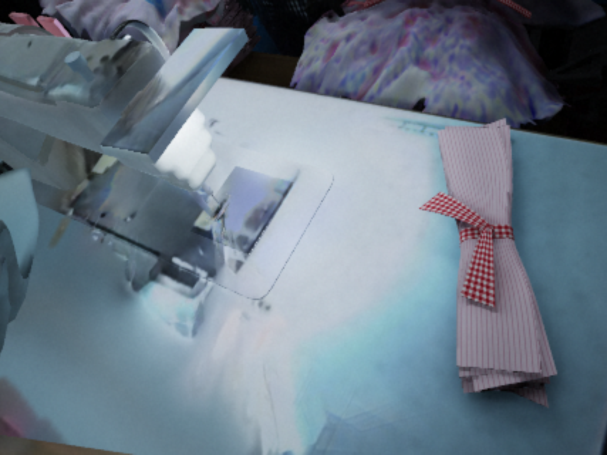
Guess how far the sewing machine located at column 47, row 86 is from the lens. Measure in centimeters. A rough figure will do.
40 cm.
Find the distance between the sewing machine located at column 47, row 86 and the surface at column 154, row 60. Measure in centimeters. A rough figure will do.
Just about 10 cm.
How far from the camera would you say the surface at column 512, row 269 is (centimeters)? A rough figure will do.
It's 37 cm away.
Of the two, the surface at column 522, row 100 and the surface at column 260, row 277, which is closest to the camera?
the surface at column 260, row 277
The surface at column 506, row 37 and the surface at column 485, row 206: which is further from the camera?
The surface at column 506, row 37 lies farther out.
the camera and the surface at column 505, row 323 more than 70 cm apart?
no
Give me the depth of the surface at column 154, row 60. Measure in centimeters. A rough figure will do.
Close to 39 cm.
